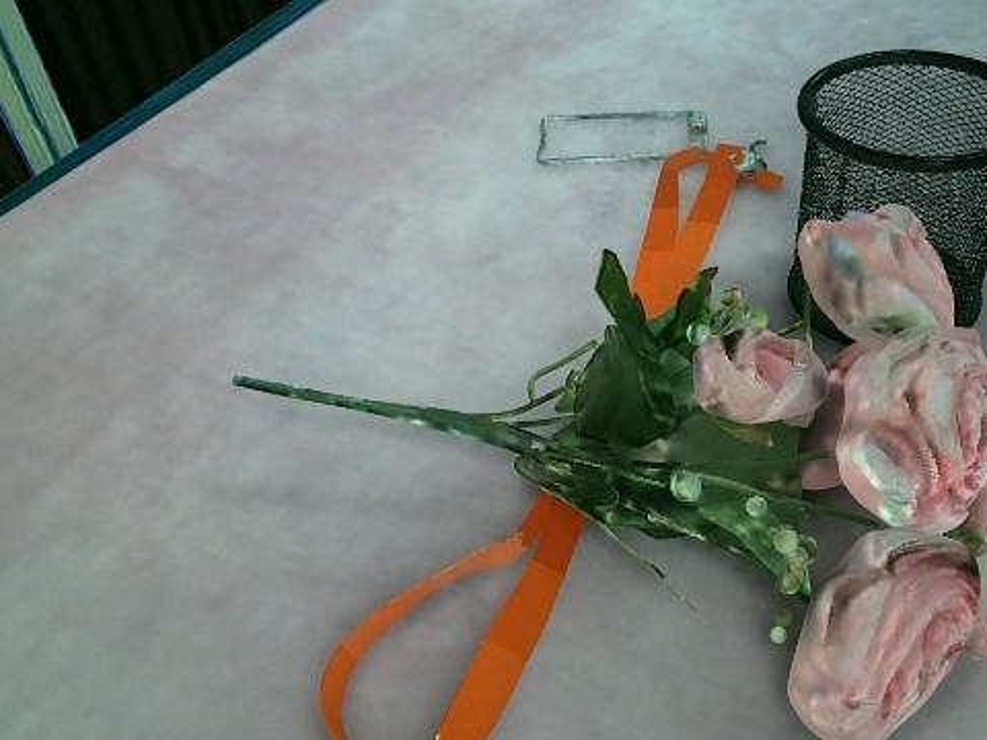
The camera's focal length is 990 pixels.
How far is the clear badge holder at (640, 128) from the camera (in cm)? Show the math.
Real size ≈ 9.6 cm
Opposite edges: (539, 139), (707, 134)
Size in pixels = √((707 − 539)² + (139 − 134)²) = 168 px
Depth = focal length × real size / size in pixels = 990 × 9.6 / 168 = 56.6 cm
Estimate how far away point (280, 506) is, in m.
0.385
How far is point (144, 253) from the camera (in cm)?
51.7
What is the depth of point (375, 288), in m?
0.482
